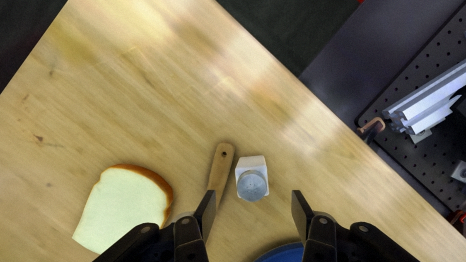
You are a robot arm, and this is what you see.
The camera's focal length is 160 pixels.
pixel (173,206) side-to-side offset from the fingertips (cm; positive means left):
12
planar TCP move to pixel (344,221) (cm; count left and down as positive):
-13, 9
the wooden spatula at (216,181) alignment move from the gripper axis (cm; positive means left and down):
5, 2
